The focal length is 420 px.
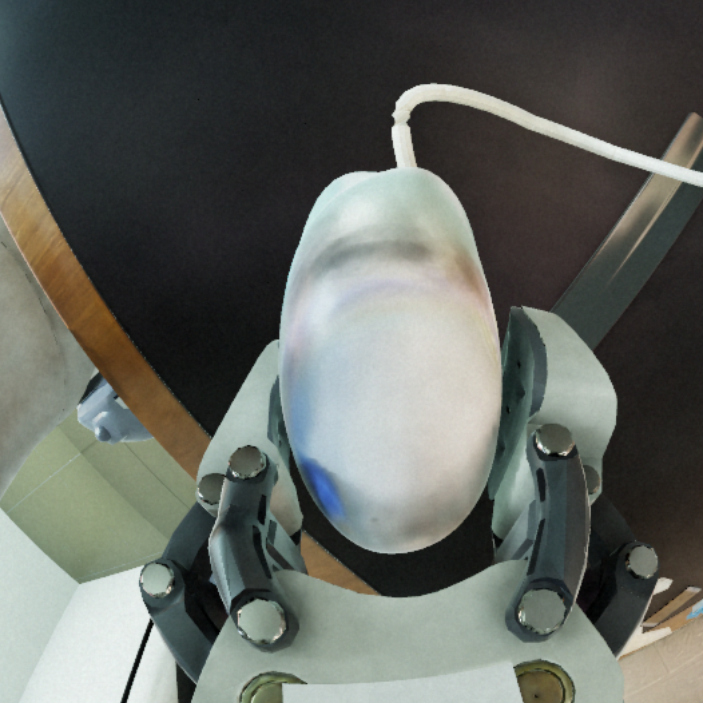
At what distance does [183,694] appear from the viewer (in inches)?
31.50

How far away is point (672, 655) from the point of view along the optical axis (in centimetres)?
36.3

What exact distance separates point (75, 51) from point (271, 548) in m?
0.263

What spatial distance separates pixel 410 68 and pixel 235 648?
0.210 metres

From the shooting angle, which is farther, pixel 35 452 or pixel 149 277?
pixel 35 452

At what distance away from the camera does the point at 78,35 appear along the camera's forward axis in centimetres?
15.6

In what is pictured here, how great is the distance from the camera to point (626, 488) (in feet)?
0.842

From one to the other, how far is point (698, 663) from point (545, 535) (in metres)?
0.652

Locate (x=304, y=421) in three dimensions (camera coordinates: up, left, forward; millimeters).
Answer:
(-14, 9, 83)

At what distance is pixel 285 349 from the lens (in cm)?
8.4

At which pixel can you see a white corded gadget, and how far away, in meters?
(388, 485), 0.082 meters

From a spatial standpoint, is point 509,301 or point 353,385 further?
point 509,301

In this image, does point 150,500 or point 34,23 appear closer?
point 34,23

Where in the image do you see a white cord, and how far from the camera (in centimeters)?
(560, 134), 12.4 centimeters

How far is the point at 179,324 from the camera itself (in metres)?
0.224

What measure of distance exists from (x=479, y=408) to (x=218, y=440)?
0.060 m

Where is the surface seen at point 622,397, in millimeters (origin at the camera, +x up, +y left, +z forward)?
(-32, -167, 224)

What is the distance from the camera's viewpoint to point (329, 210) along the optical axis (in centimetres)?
8.7

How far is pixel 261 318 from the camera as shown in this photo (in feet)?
0.718
